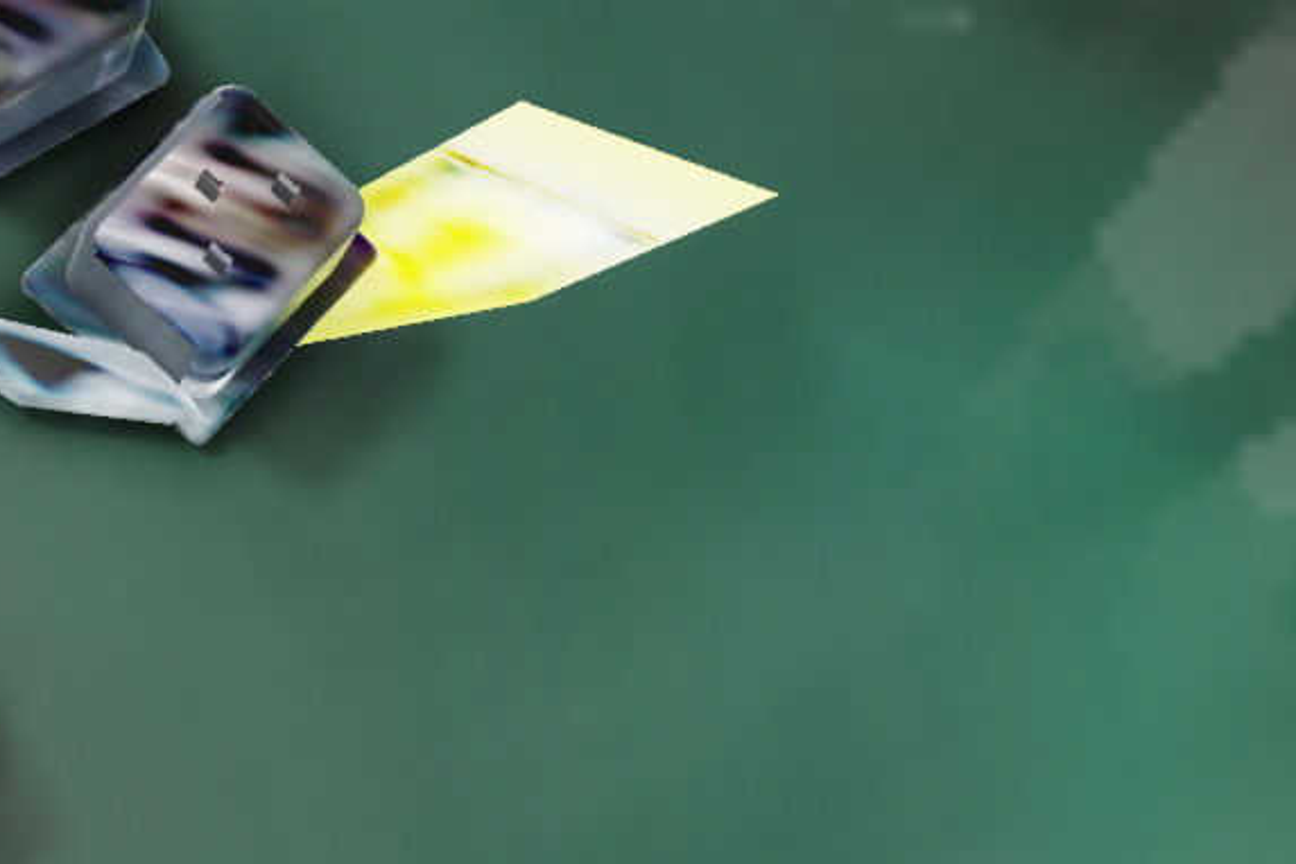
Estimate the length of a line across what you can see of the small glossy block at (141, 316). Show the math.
Physical span ≈ 6.3 cm
Edges: (27, 406), (333, 167)
Span in pixels = √((333 − 27)² + (406 − 167)²) = 388 px
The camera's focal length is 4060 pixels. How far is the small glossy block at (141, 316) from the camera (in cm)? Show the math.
Distance from the camera = focal length × physical span / span in pixels = 4060 × 6.3 / 388 = 65.9 cm
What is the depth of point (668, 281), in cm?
69.3
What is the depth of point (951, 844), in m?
0.683
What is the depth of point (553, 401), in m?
0.683
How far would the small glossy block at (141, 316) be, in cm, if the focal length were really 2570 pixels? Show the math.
Distance from the camera = focal length × physical span / span in pixels = 2570 × 6.3 / 388 = 41.7 cm
